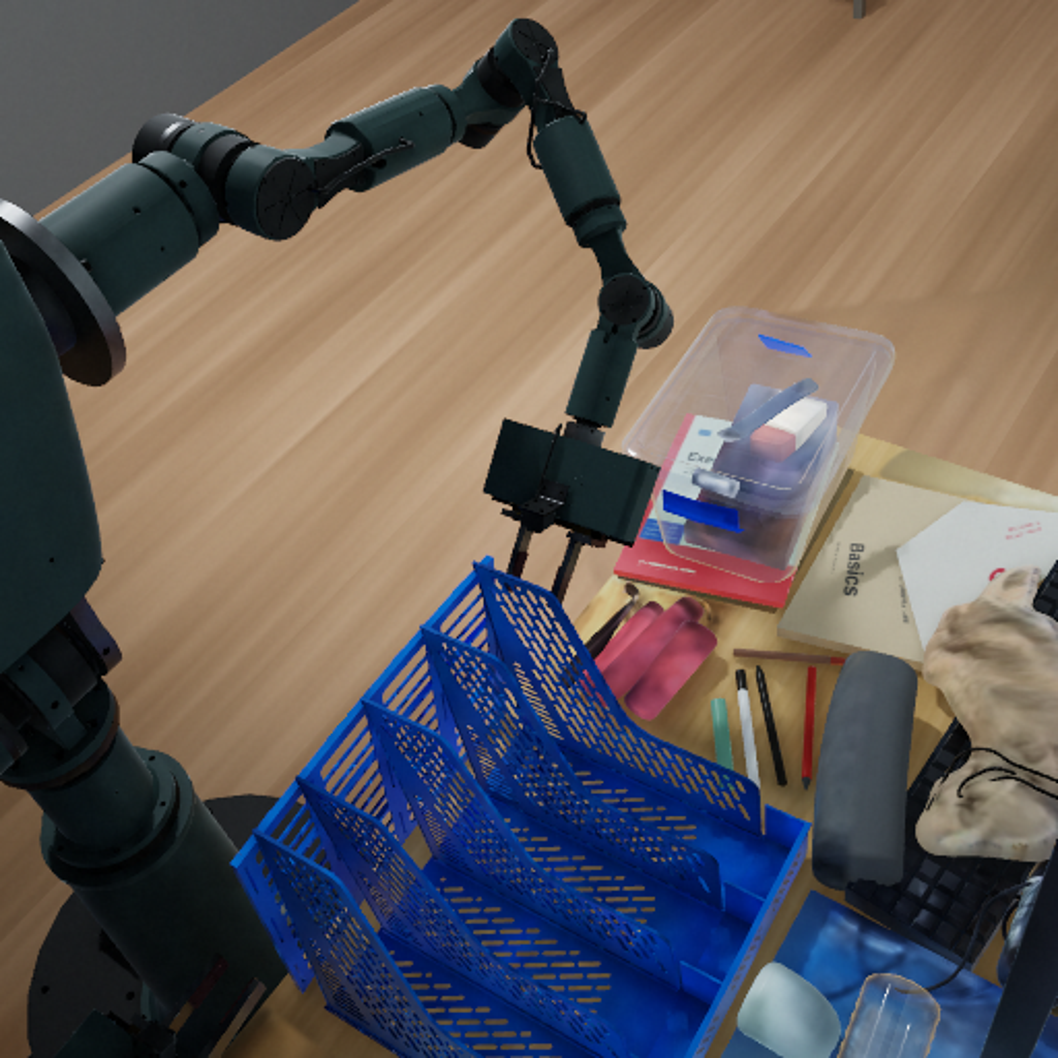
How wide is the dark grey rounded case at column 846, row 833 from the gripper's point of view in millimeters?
approximately 75mm
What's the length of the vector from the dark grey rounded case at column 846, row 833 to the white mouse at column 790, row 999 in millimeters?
approximately 146mm
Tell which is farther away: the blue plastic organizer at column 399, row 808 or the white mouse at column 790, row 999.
the blue plastic organizer
